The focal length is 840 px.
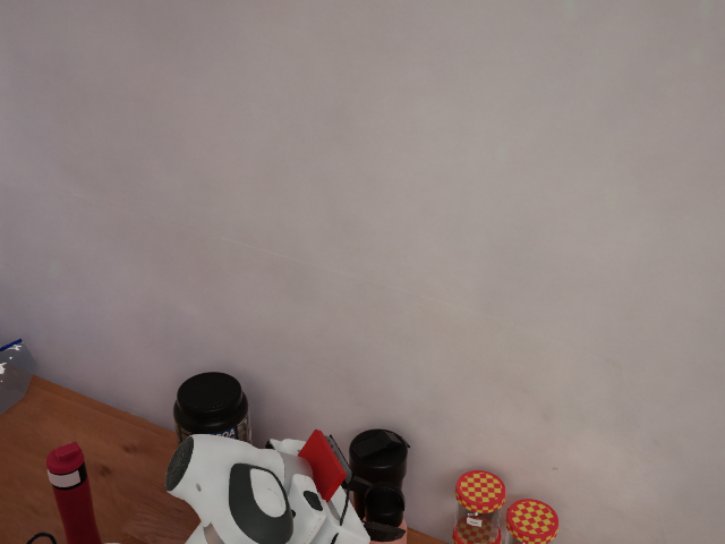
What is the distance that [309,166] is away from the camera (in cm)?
123.5

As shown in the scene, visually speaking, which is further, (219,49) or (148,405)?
(148,405)

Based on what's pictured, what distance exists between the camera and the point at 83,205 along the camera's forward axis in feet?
4.990

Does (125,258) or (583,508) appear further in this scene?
(125,258)

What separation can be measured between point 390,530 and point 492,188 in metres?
0.482

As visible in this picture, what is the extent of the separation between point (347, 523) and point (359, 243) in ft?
1.330

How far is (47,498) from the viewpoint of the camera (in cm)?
153.9

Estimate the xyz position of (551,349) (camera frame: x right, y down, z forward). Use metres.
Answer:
(0.263, 0.108, 1.175)

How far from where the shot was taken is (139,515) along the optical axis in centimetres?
150.5

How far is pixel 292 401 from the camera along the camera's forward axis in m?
1.484

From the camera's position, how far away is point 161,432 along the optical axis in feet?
5.566

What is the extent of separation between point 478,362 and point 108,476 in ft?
2.553

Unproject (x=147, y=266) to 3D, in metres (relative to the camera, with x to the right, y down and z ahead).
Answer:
(-0.385, -0.009, 1.511)

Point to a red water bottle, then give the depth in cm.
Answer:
(77, 506), 129.5 cm

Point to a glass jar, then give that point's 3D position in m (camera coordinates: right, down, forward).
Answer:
[480, 523], at (0.180, 0.382, 1.281)

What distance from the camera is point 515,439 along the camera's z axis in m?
1.277

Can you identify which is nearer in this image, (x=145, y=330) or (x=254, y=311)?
(x=254, y=311)

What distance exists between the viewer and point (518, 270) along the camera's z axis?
114.3 cm

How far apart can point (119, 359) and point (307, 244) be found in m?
0.589
